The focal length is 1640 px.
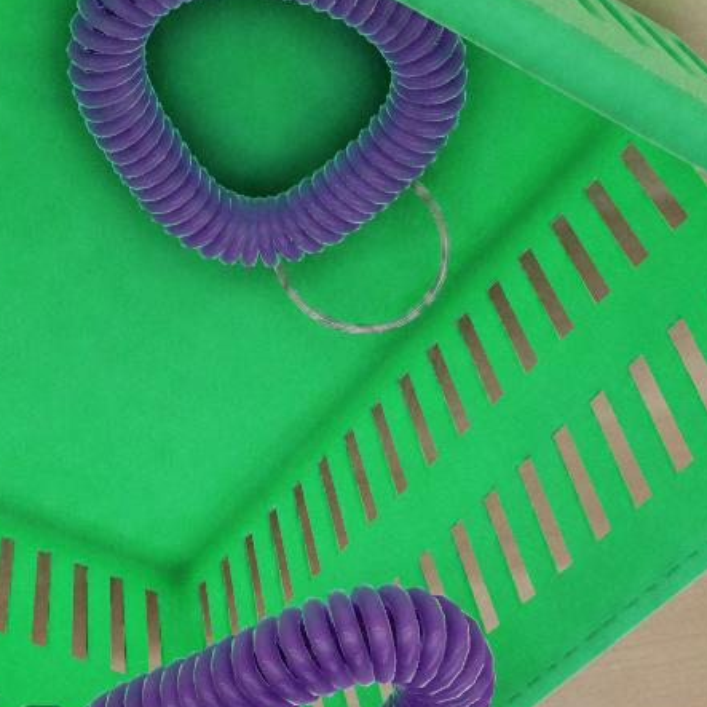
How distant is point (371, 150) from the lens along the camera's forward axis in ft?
0.693

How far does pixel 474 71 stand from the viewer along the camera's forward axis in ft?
0.705

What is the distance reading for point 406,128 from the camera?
20.8 centimetres

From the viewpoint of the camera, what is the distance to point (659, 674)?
31.9cm

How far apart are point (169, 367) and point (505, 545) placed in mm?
75

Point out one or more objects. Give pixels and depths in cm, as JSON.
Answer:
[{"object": "purple spring keychain", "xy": [331, 645], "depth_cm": 15.8}]

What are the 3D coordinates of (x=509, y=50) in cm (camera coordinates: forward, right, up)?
(14.5, 1.4, 2.7)

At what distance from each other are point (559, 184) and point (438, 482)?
0.148 feet

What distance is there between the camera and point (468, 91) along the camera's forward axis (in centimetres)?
21.7

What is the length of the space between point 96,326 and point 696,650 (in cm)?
14.0

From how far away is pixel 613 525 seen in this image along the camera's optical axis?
0.680ft

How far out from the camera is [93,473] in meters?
0.261

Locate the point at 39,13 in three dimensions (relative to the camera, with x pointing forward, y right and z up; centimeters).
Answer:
(20.1, -3.9, 4.3)

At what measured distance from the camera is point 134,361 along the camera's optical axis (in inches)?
9.63

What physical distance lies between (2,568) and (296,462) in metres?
0.057
